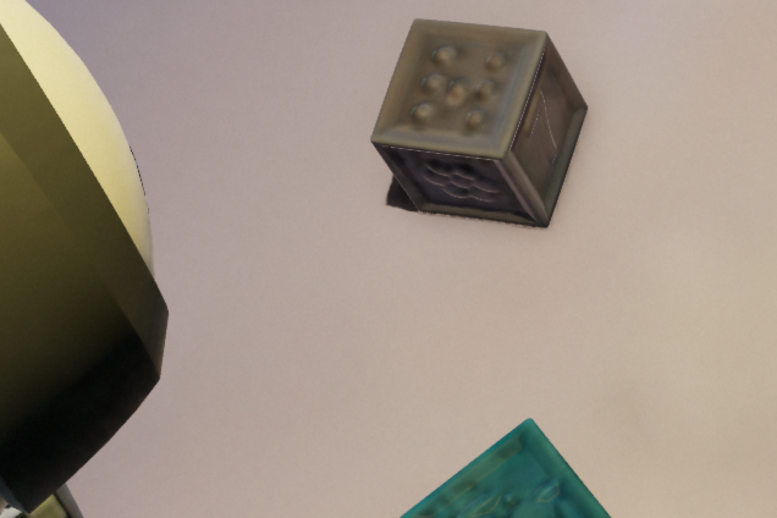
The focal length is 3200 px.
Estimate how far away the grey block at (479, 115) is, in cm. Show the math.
Actual size ≈ 7.5 cm
Edges: (466, 217), (492, 25)
Apparent size = √((492 − 466)² + (217 − 25)²) = 194 px
Depth = focal length × actual size ÷ apparent size = 3200 × 7.5 ÷ 194 = 123.7 cm
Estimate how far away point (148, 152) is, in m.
1.28
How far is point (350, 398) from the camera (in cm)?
118.7
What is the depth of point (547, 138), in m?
1.18
